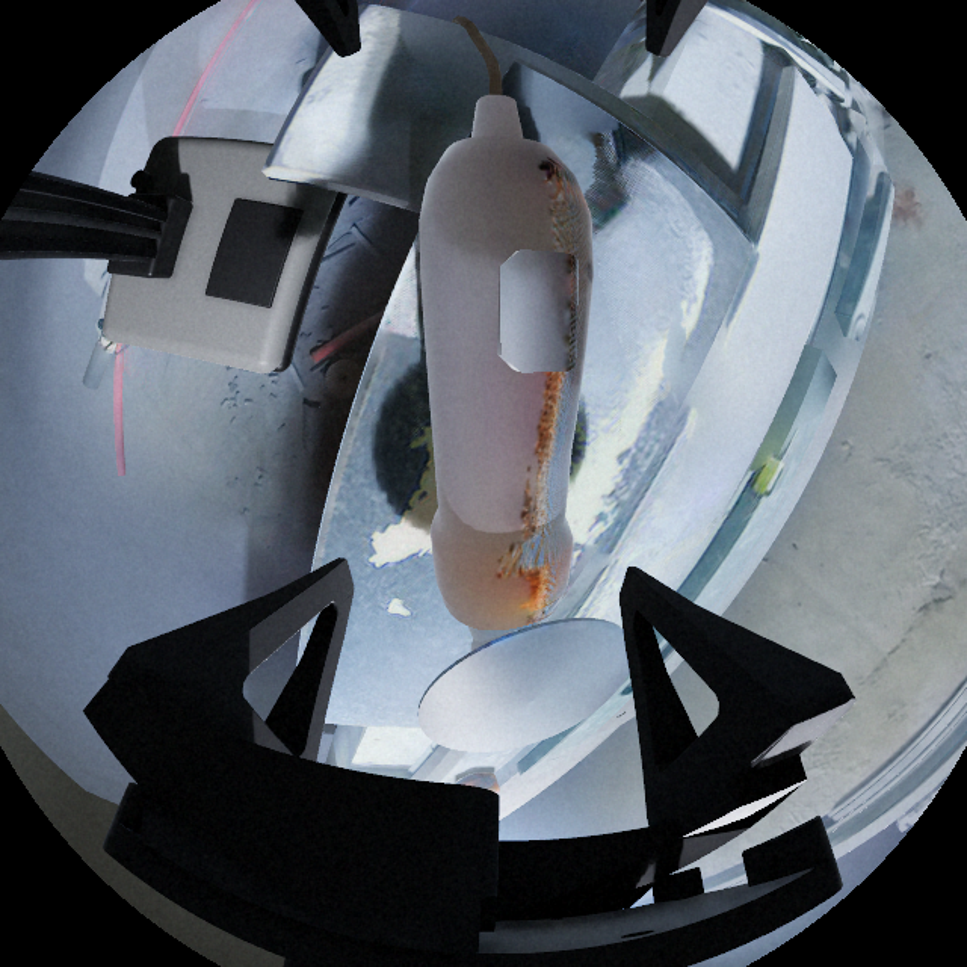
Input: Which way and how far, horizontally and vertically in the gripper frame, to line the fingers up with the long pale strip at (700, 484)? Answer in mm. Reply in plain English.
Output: Aligning the claw with the long pale strip at (700, 484) in the tool frame takes 166 millimeters right and 44 millimeters down.
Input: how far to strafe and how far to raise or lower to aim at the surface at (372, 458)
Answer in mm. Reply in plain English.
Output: Relative to where the gripper currently aims, the surface at (372, 458) lies 62 millimeters left and 3 millimeters up.
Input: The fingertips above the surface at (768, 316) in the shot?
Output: No.
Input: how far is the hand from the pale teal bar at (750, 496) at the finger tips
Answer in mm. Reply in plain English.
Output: From the end effector fingertips to the pale teal bar at (750, 496) it is 281 millimeters.
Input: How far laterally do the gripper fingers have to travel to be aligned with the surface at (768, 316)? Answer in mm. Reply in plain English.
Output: The lateral move that lines the hand up with the surface at (768, 316) is 213 millimeters right.
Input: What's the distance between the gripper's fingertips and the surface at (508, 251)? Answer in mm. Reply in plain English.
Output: Distance from the fingertips to the surface at (508, 251): 102 millimeters.
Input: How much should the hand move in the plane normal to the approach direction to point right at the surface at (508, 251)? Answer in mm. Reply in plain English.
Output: The sideways and vertical offset from the gripper's axis to the surface at (508, 251) is 6 millimeters right and 97 millimeters up.
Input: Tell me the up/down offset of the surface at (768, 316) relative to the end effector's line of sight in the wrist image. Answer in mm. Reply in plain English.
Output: In the tool frame, the up-or-down offset from the tool line to the surface at (768, 316) is 96 millimeters up.
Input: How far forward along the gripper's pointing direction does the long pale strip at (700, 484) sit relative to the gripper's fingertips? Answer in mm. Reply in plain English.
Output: In the pointing direction, the distance still to close between the jaws and the long pale strip at (700, 484) is 156 millimeters.
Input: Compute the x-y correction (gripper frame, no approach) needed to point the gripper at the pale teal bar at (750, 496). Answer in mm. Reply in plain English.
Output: To line the gripper up with the pale teal bar at (750, 496) in its own frame, it should move 226 millimeters right and 56 millimeters down.
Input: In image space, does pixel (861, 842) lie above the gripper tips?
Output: No.
